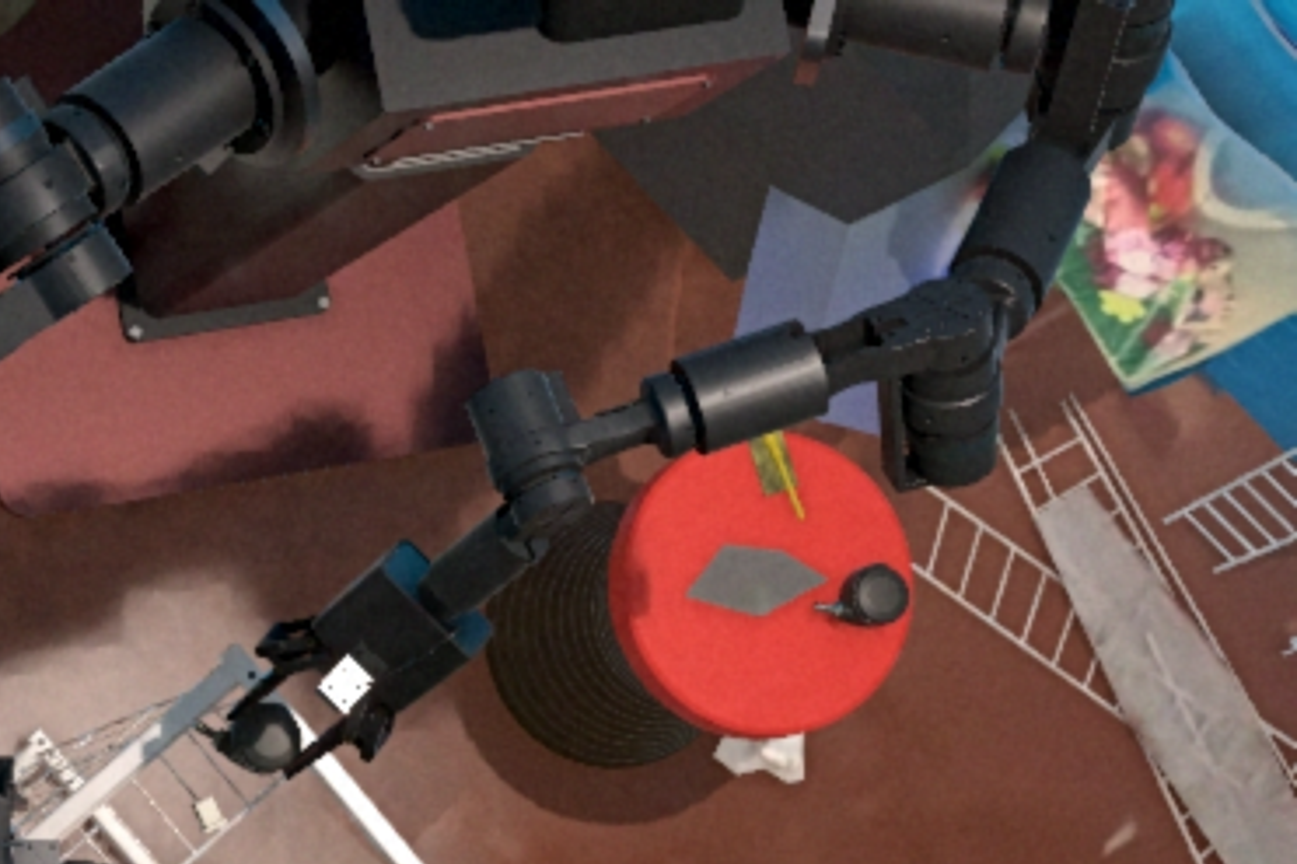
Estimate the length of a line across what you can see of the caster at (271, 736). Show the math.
Real size ≈ 6.3 cm
Opposite edges: (219, 752), (300, 728)
Size in pixels = sqrt((300 - 219)^2 + (752 - 728)^2) = 84 px
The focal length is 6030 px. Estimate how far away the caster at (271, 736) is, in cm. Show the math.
Depth = focal length * real size / size in pixels = 6030 * 6.3 / 84 = 452.2 cm
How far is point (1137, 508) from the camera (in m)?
5.65
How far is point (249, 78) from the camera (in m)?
4.33
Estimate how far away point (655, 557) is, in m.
5.07
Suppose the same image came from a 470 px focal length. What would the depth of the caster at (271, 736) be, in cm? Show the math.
Depth = focal length * real size / size in pixels = 470 * 6.3 / 84 = 35.2 cm
